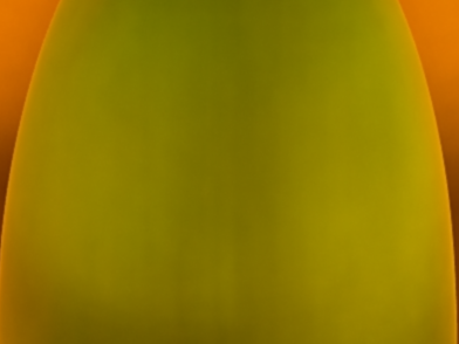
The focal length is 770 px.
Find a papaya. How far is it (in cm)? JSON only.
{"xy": [189, 274], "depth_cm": 7.7}
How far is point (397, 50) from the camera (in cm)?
8.7
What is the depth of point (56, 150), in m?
0.09
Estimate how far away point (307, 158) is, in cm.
7.9
